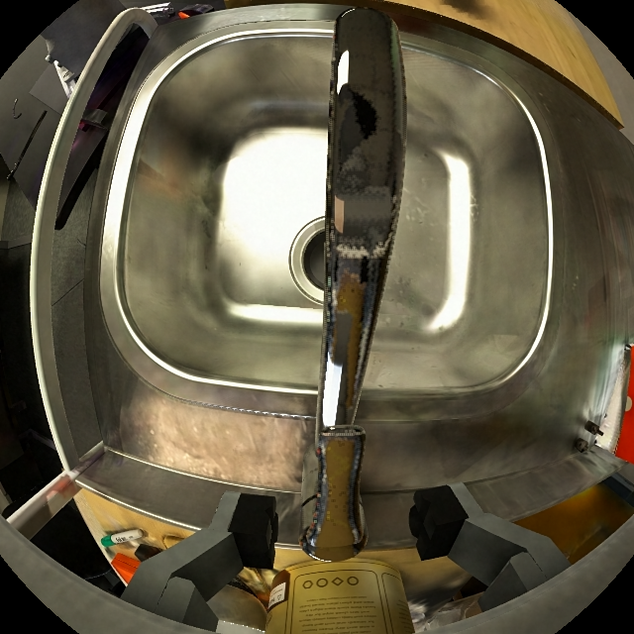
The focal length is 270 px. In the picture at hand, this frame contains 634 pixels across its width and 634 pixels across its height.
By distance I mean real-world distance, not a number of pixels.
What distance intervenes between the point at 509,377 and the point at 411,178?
11.20 inches

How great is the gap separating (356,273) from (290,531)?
0.210m

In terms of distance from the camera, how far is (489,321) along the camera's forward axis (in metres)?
0.292

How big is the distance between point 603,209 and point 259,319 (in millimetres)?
492

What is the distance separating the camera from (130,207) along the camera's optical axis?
19.7 centimetres

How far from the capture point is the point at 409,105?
0.276 meters

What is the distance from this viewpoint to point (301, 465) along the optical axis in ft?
0.727

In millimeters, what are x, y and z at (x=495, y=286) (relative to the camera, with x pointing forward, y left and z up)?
(290, -224, 38)

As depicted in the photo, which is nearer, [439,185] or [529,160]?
[529,160]

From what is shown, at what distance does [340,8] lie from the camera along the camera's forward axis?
0.162 m

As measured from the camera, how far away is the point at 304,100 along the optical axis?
291mm

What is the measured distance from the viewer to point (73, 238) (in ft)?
3.527

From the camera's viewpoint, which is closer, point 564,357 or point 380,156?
point 380,156

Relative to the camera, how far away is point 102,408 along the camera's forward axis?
21.7 centimetres

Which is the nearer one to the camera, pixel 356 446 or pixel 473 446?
pixel 356 446

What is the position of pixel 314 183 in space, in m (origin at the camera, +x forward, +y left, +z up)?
(0.335, 0.003, 0.178)

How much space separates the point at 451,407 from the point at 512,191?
0.852 feet
